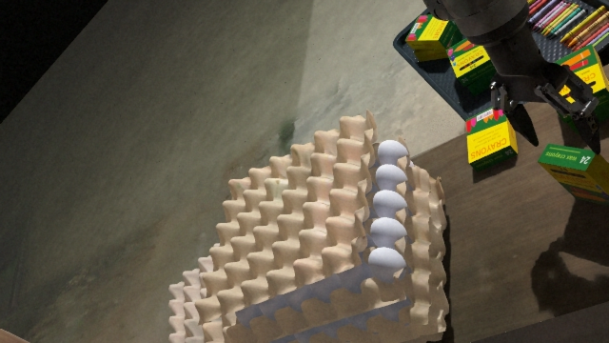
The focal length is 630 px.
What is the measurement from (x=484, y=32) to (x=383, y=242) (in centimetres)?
28.3

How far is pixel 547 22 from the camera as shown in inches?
45.82

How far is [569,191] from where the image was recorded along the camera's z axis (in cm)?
81.3

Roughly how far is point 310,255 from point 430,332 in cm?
18.0

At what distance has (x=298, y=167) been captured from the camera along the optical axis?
0.949m

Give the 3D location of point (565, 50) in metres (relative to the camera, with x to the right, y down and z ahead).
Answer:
(0.457, -0.212, 1.110)

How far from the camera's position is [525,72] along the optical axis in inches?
26.60

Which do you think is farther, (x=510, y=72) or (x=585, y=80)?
(x=585, y=80)

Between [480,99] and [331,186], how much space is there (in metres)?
0.436

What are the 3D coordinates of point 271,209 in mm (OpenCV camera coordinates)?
(-49, 56, 940)

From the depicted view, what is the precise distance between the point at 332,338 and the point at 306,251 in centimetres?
12.5

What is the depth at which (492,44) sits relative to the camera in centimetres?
66.1

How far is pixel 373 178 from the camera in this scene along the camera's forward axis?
0.881 m

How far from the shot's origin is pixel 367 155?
2.768 feet

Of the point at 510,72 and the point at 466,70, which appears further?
the point at 466,70

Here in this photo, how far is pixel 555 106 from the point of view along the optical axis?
67.5 cm

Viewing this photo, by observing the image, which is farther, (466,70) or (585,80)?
(466,70)
